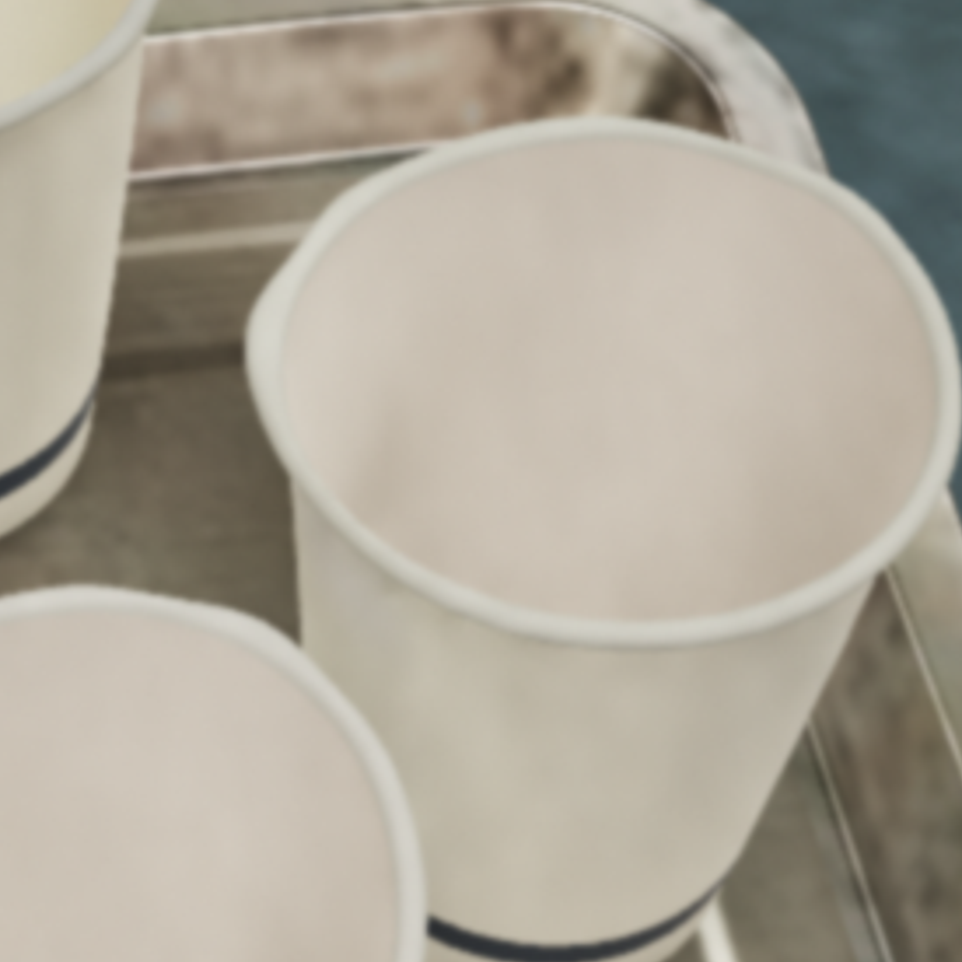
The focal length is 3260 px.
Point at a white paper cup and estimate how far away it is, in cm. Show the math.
Location: (634, 432)
Endpoints: (553, 119), (710, 905)
Span in the image = √((710 - 553)² + (905 - 119)²) = 802 px
Real span ≈ 9.4 cm
Distance = focal length · real span / span in the image = 3260 · 9.4 / 802 = 38.2 cm
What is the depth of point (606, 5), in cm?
47.7
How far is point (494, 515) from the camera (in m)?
0.410
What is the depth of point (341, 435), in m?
0.381
